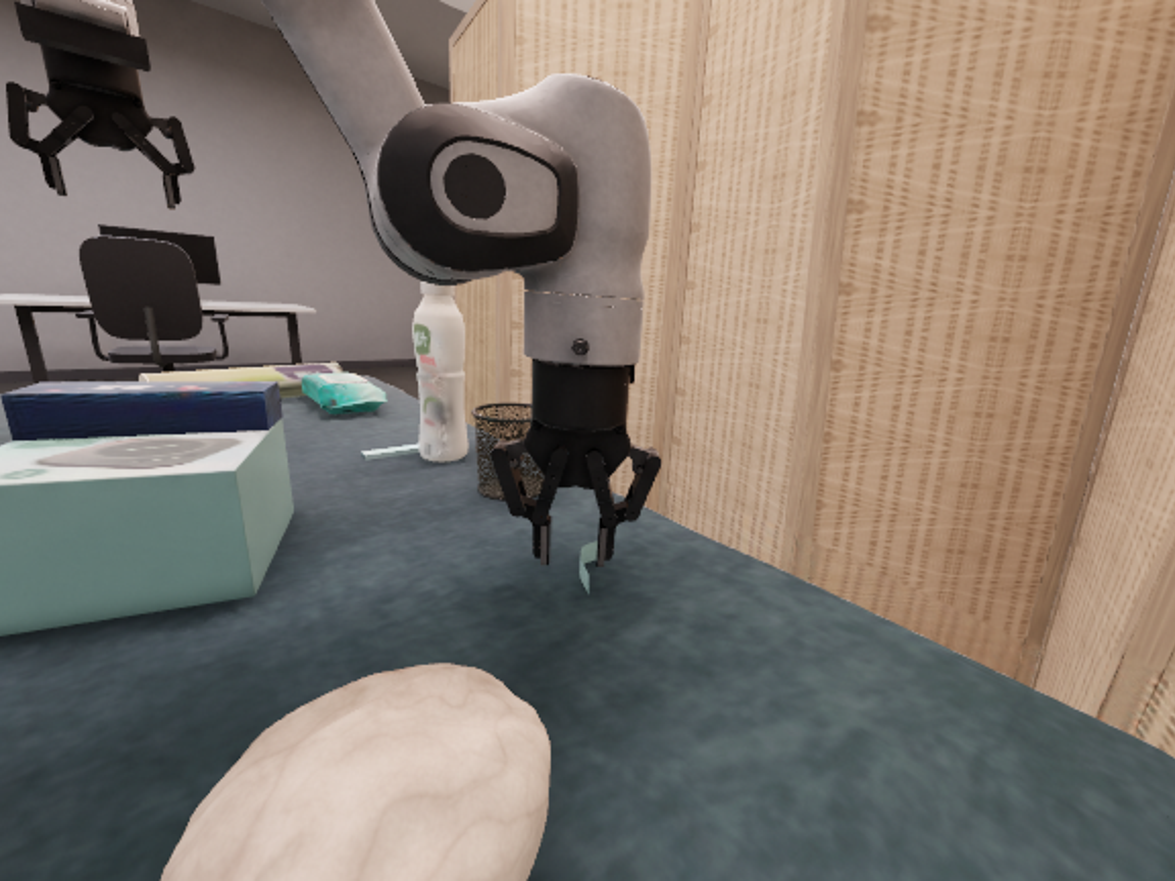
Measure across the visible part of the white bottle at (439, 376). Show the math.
Physical span ≈ 22.0 cm
Endpoints: (437, 293), (441, 460)
Apparent span = sqrt((441 - 437)^2 + (460 - 293)^2) = 167 px
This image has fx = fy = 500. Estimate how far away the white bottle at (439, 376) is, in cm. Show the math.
Distance = focal length * physical span / apparent span = 500 * 22.0 / 167 = 65.9 cm
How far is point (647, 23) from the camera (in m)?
1.172
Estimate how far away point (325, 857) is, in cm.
15.0
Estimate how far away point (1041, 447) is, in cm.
92.3
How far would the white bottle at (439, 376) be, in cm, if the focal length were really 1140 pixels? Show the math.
Distance = focal length * physical span / apparent span = 1140 * 22.0 / 167 = 150.2 cm
